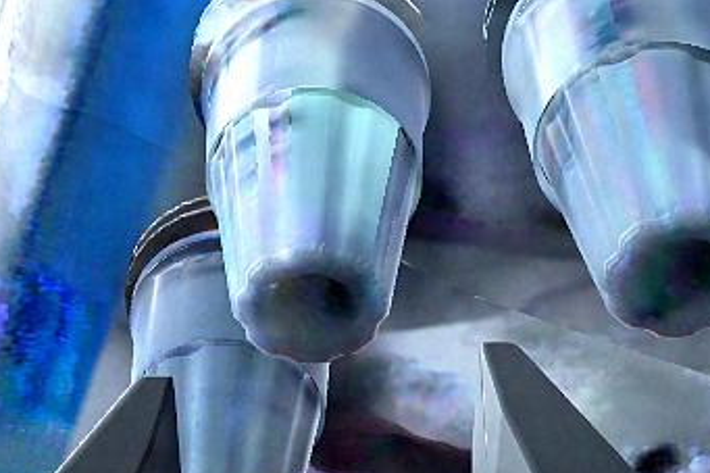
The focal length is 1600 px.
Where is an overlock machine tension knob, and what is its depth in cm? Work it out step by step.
Location: (332, 226)
Edges: (206, 176), (422, 176)
Apparent span = 422 - 206 = 216 px
True span ≈ 2.2 cm
Distance from the camera = focal length × true span / apparent span = 1600 × 2.2 / 216 = 16.3 cm
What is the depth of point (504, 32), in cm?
17.1
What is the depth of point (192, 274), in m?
0.187
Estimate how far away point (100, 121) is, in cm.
19.5
